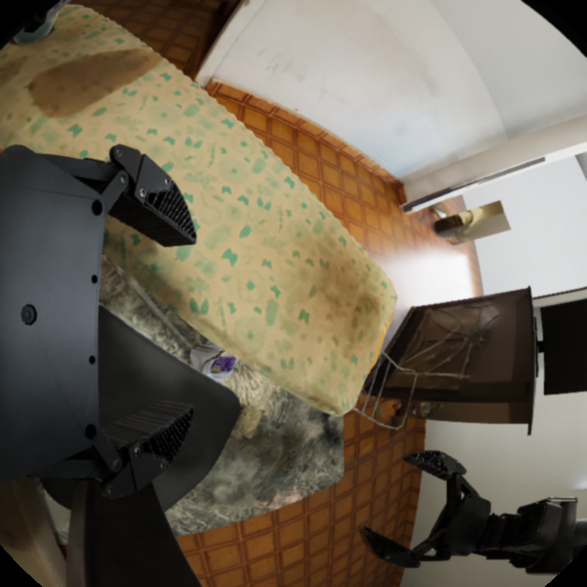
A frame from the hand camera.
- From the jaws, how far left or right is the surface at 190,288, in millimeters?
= 32 to the left
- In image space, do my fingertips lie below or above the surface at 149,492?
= above
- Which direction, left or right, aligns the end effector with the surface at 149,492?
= left
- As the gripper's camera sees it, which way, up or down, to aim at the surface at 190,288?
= up
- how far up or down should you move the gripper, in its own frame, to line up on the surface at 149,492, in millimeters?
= 335 down
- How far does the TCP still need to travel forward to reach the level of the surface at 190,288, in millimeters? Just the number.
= 55
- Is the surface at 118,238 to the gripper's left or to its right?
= left
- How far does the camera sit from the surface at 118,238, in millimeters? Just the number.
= 209
